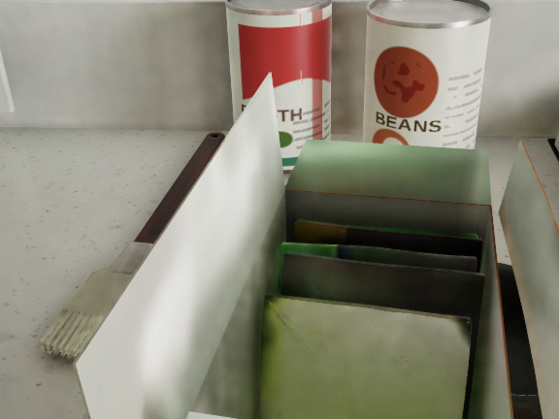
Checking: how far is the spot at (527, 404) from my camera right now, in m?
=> 0.258 m
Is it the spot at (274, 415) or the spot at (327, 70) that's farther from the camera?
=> The spot at (327, 70)
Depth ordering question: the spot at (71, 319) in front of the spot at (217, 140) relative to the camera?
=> Yep
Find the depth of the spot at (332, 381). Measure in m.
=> 0.203 m
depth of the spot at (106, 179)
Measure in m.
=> 0.476 m
